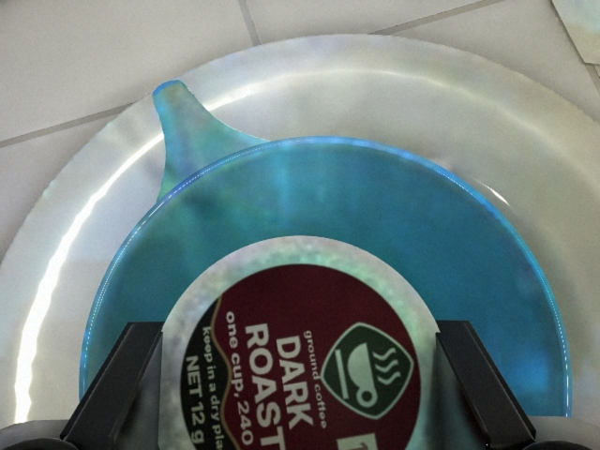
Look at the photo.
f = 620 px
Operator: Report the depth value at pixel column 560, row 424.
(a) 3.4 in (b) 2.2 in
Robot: a
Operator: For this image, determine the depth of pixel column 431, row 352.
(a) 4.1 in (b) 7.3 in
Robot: a
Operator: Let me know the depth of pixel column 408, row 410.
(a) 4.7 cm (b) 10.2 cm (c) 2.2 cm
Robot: b
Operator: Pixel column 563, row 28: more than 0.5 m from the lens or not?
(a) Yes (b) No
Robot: b
